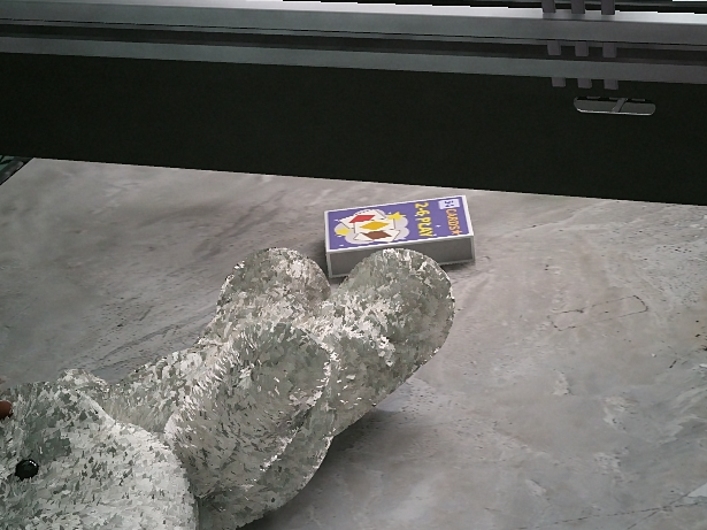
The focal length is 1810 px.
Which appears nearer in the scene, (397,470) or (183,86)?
(183,86)

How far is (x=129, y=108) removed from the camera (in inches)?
19.07

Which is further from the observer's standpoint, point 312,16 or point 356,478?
point 356,478

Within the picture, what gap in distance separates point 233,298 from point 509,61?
22.67 inches

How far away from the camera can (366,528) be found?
2.829ft

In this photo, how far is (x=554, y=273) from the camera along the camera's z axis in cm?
106.0

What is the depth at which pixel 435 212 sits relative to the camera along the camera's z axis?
1105 mm

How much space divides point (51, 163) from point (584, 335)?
457mm

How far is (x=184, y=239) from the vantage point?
1151 millimetres

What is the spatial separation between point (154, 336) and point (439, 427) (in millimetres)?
202

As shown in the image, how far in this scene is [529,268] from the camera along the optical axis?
3.504 ft

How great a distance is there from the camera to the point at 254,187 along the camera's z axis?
1.206 meters

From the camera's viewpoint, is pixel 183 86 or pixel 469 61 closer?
pixel 469 61

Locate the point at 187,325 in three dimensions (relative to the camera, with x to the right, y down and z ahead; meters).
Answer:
(-0.097, 0.036, 1.053)

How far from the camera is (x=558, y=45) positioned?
40.2 cm

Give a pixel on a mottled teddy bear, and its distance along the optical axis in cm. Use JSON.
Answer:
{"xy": [133, 475], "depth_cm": 77.6}

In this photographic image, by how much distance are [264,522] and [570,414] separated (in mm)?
170

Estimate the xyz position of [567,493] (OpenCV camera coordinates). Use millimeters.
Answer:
(103, 110, 869)
